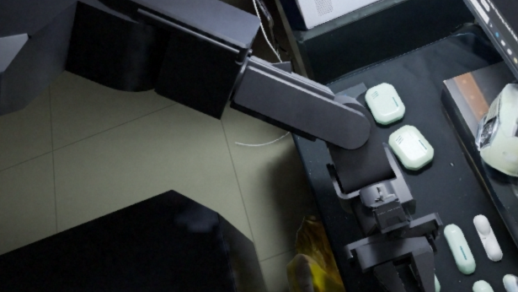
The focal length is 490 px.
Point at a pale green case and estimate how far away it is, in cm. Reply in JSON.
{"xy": [410, 144], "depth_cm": 66.6}
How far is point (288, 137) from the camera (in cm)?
103.3
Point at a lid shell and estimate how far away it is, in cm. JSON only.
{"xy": [461, 261], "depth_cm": 59.0}
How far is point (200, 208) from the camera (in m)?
0.74
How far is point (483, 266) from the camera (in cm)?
59.5
